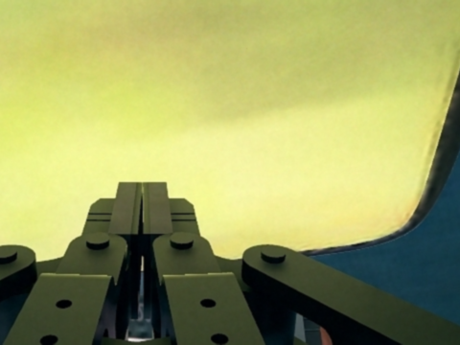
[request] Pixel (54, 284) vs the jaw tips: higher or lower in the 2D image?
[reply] In the 2D image, pixel (54, 284) appears lower than the jaw tips.
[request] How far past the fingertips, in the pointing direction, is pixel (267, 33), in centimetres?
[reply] Pixel (267, 33): 3.9 centimetres.
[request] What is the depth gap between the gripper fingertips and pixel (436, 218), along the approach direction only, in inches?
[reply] That'd be 4.1 inches.
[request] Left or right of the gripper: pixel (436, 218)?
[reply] My answer: right.
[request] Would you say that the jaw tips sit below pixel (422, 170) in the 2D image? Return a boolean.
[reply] True.
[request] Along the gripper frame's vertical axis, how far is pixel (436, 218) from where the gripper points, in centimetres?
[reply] Shift 4.7 centimetres down.
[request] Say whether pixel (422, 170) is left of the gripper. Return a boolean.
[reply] False
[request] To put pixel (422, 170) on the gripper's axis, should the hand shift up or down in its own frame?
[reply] The gripper should go down.
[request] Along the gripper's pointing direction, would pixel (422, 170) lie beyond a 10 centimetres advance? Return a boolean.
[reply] False
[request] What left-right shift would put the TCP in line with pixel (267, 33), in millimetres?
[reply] It comes to 40 millimetres right.
